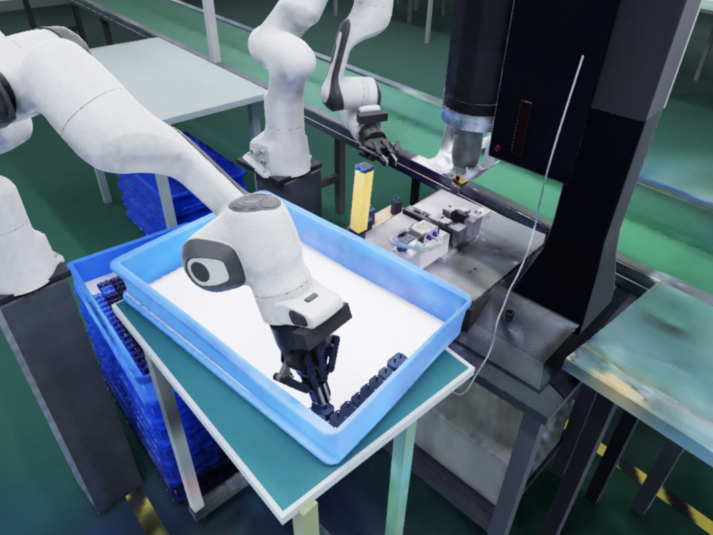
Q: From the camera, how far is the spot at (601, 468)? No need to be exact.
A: 1.6 m
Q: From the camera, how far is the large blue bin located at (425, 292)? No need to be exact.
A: 1.1 m
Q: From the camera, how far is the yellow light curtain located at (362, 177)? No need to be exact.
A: 1.2 m
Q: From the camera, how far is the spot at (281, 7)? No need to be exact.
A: 1.4 m
